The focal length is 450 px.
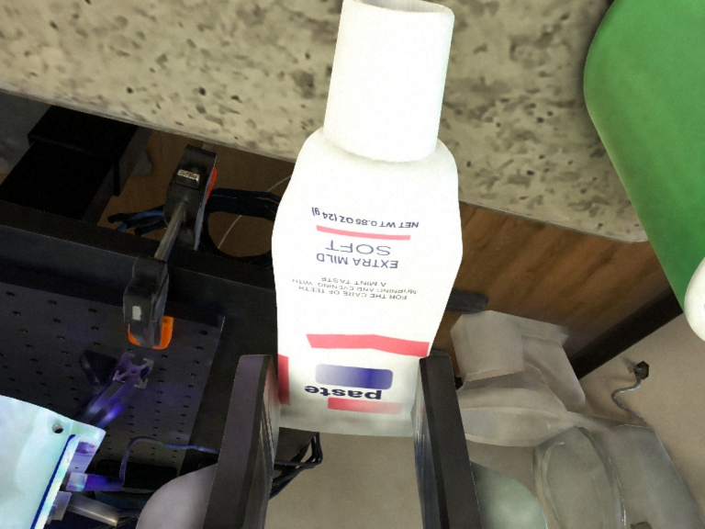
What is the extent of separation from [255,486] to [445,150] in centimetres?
6.8

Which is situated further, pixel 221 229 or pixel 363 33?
pixel 221 229

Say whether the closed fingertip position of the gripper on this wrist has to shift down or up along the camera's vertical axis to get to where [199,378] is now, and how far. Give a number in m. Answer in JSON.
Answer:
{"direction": "down", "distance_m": 0.073}

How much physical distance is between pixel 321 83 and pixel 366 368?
0.316 ft

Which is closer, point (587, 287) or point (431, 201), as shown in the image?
point (431, 201)

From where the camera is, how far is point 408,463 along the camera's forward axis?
1877 millimetres

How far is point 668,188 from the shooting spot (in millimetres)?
93

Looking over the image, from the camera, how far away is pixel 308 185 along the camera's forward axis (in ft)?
0.216

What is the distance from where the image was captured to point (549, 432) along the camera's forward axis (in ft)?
5.191

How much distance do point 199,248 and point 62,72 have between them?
38.9 cm

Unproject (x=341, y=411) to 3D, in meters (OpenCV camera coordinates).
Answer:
(-0.003, 0.037, 0.113)

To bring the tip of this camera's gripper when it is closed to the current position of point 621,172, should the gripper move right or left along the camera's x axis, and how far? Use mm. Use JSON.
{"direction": "right", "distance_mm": 72}

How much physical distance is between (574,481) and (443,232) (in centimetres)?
178.2

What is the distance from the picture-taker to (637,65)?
0.350ft

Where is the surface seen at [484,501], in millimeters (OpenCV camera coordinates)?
(23, 42, 80)

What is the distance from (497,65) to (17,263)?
0.314 meters

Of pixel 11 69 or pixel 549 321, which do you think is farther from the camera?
pixel 549 321

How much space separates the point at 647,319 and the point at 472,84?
186.7 centimetres

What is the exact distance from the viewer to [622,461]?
4.736 feet

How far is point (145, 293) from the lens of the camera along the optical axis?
25.0 centimetres

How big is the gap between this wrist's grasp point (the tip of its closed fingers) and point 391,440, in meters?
1.953

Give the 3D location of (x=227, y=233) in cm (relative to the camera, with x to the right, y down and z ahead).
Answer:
(-40.2, -9.9, 144.5)

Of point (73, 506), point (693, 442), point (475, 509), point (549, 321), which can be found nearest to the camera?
point (475, 509)

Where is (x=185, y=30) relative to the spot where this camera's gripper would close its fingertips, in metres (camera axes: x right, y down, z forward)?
(-0.049, -0.098, 0.027)

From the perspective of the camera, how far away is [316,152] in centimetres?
6.5

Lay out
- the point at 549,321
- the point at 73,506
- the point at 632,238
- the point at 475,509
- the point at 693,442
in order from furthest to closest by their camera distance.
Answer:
the point at 549,321 → the point at 693,442 → the point at 73,506 → the point at 632,238 → the point at 475,509

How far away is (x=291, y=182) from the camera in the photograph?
2.82 inches
